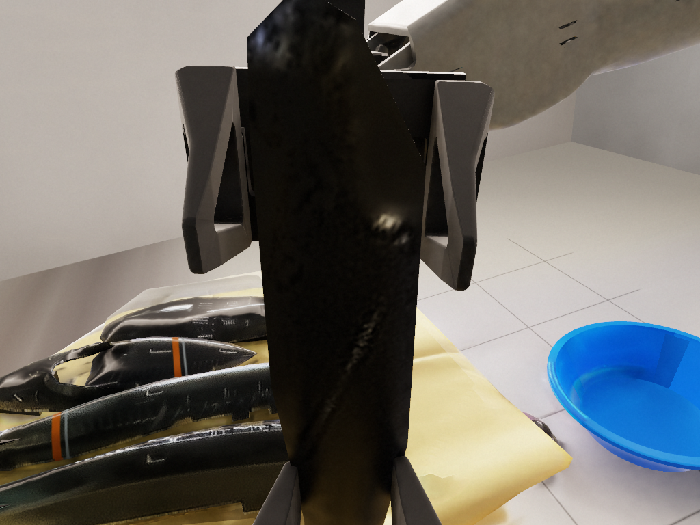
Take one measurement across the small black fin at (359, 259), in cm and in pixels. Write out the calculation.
Real span ~ 2.8 cm
Edge pixels: (261, 268), (420, 255)
Span in pixels = sqrt((420 - 261)**2 + (268 - 255)**2) = 160 px
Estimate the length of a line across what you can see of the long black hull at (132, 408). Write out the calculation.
Real span ~ 4.5 cm
Edge pixels: (128, 389), (139, 438)
Span in pixels = sqrt((139 - 128)**2 + (438 - 389)**2) = 50 px
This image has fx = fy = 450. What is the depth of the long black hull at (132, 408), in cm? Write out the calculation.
Depth = focal length * real span / span in pixels = 450 * 4.5 / 50 = 40.5 cm
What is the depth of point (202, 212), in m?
0.11
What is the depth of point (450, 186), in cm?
12.0
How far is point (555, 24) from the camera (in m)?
0.26
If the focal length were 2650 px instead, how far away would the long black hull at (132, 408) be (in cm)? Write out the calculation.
Depth = focal length * real span / span in pixels = 2650 * 4.5 / 50 = 238.5 cm
